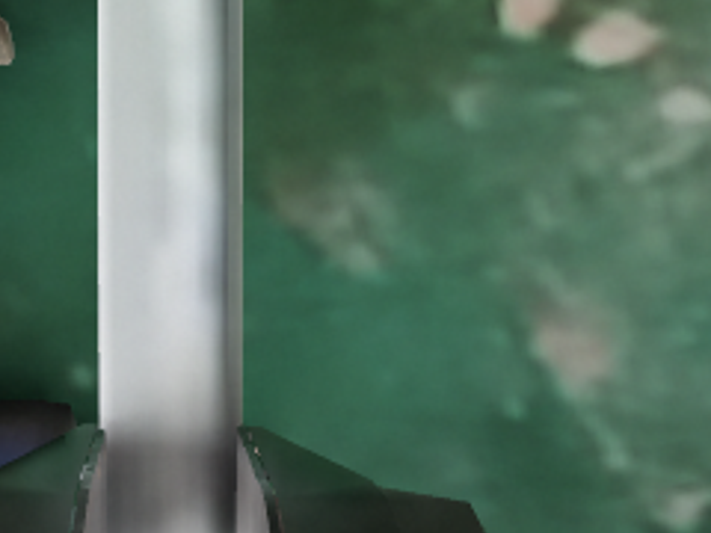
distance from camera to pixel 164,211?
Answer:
114 millimetres
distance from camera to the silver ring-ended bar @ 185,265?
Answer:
115 millimetres
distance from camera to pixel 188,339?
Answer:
116 millimetres
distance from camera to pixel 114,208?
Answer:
114 millimetres
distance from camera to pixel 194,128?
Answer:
114 millimetres
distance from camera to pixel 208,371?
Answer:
116 millimetres
